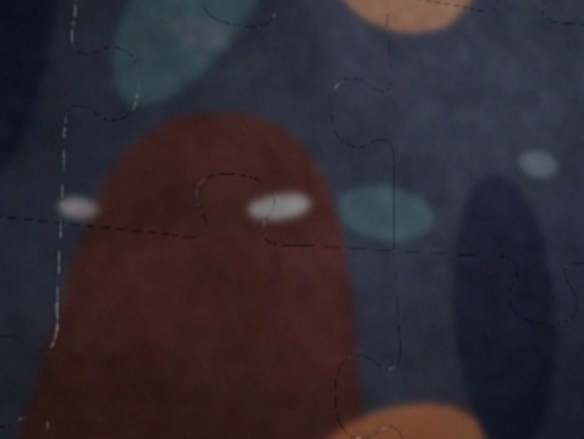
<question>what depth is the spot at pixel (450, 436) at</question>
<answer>5.2 in</answer>
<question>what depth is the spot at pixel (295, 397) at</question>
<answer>4.9 in</answer>
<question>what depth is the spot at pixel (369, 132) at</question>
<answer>5.6 in</answer>
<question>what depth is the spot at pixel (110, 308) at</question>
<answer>4.8 in</answer>
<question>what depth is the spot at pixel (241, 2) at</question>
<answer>5.6 in</answer>
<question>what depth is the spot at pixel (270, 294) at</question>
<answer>5.1 in</answer>
